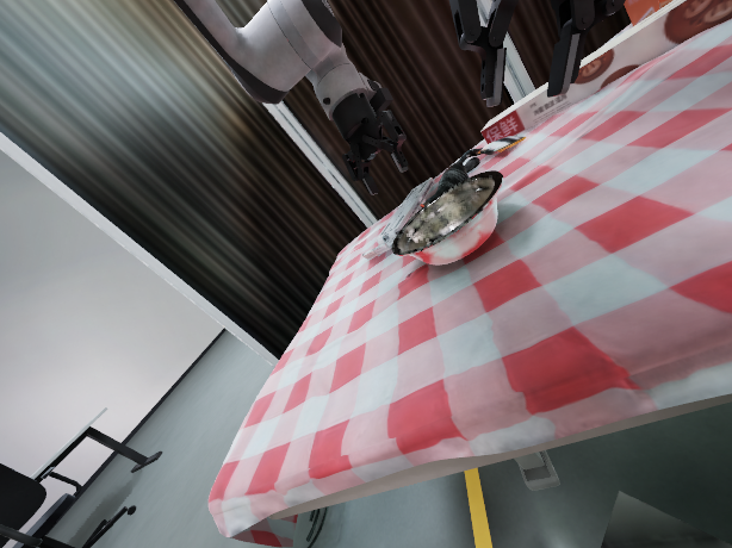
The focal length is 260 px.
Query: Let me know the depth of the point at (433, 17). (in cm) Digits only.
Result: 59.1
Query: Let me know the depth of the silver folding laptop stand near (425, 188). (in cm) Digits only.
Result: 57.1
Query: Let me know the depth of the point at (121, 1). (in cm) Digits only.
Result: 60.0
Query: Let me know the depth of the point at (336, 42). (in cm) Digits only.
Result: 42.4
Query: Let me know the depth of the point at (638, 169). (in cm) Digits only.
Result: 19.6
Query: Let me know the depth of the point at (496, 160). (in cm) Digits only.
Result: 43.0
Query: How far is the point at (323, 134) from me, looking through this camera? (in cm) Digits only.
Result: 75.1
